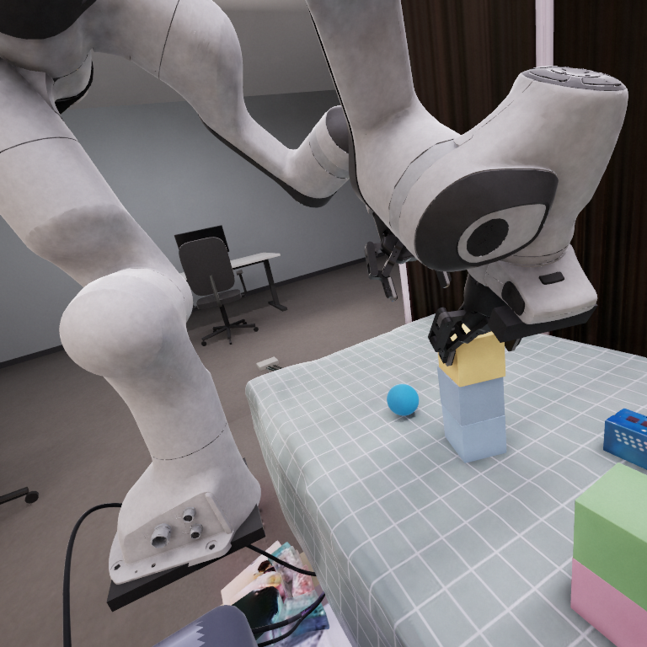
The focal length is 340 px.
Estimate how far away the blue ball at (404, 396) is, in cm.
65.9
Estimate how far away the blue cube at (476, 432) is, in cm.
55.2
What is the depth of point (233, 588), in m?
0.766
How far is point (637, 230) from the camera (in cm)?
83.0
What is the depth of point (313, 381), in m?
0.909
